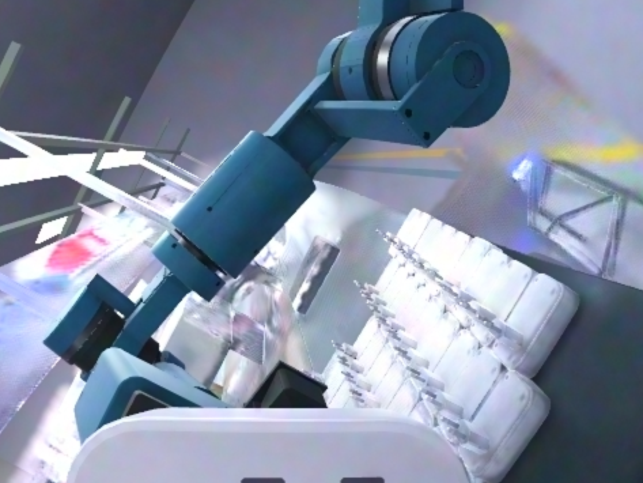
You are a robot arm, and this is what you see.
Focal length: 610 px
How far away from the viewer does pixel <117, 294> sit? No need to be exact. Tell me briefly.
Pixel <117, 294> is at a depth of 44 cm.

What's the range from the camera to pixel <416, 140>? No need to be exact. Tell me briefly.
In this image, the depth of pixel <416, 140> is roughly 36 cm.

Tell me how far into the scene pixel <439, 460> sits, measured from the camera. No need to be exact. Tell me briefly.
The z-distance from the camera to pixel <439, 460> is 8 cm.

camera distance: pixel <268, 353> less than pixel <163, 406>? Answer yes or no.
no

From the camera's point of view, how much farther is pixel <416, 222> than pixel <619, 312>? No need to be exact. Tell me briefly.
Measured from the camera, pixel <416, 222> sits behind pixel <619, 312> by 51 cm.

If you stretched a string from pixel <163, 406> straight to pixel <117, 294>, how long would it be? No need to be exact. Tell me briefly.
The direct distance between pixel <163, 406> and pixel <117, 294> works out to 23 cm.

